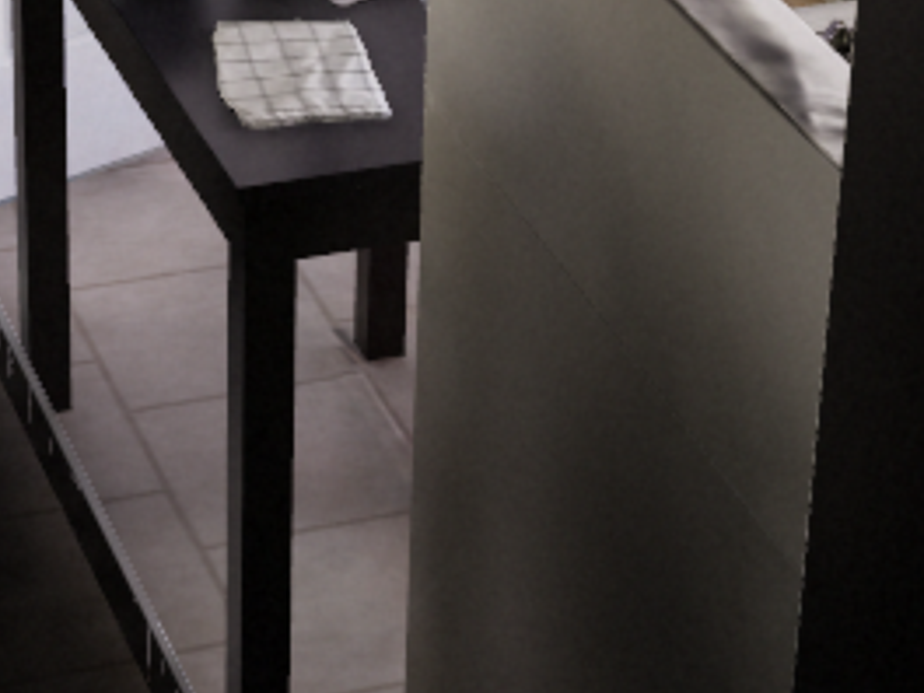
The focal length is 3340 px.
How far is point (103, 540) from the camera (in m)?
3.645
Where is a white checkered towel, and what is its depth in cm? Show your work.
Position in the image: (313, 85)
Opposite edges: (217, 77), (370, 64)
Span in pixels = √((370 - 217)² + (77 - 64)²) = 154 px
Real span ≈ 14.9 cm
Depth = focal length · real span / span in pixels = 3340 · 14.9 / 154 = 323.2 cm
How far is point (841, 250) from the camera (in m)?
1.989
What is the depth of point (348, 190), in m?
3.035
